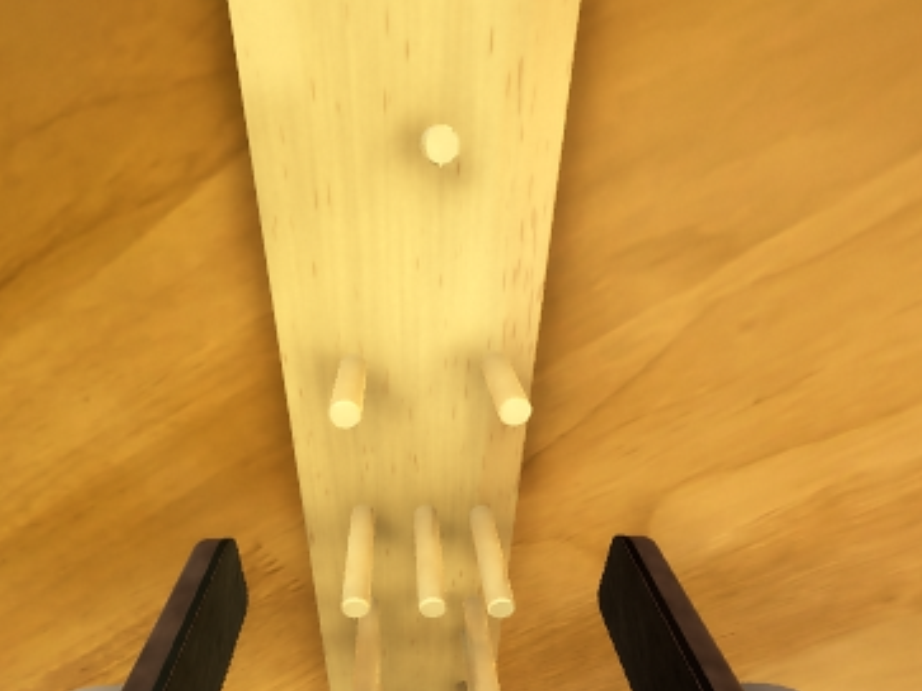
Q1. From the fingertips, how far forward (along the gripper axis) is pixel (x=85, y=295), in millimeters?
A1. roughly 17 millimeters

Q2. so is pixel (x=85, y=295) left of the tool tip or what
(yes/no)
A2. yes

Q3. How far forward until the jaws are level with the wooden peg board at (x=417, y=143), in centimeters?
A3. roughly 0.8 centimeters

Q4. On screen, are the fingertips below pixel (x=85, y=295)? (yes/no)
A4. yes

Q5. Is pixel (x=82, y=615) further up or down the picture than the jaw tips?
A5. down

